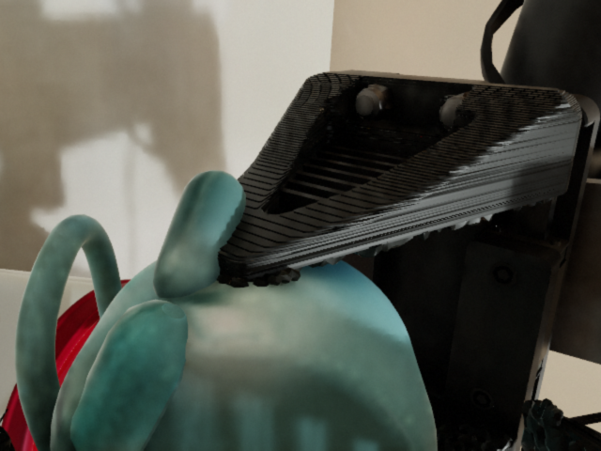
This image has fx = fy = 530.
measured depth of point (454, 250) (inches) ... 5.7
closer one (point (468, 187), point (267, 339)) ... point (267, 339)
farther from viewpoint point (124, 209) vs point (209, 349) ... point (124, 209)
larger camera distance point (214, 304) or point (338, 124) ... point (338, 124)
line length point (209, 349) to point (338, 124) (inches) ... 3.0
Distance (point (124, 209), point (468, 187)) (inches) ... 10.6
